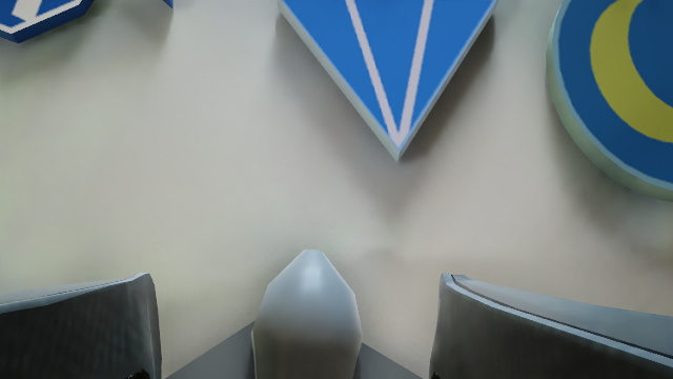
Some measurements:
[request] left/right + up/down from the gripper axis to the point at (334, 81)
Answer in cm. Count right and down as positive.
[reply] 0.5, -2.0
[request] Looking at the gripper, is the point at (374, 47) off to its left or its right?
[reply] right
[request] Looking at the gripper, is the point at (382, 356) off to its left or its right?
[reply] right
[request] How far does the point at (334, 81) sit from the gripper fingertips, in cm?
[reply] 5.7
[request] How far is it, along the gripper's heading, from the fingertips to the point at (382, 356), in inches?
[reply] 0.6
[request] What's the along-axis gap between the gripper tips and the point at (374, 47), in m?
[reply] 0.053
